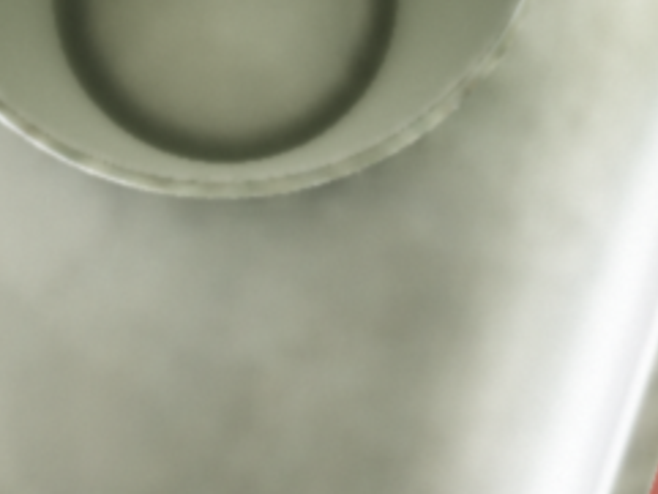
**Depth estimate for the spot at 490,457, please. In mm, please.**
191 millimetres

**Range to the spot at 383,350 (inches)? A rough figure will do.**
8 inches

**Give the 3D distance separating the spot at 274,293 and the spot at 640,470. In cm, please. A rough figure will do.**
6 centimetres

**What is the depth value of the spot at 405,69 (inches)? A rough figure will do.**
6 inches

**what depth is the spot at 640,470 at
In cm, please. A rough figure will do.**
18 centimetres

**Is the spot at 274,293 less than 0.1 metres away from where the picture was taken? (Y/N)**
N

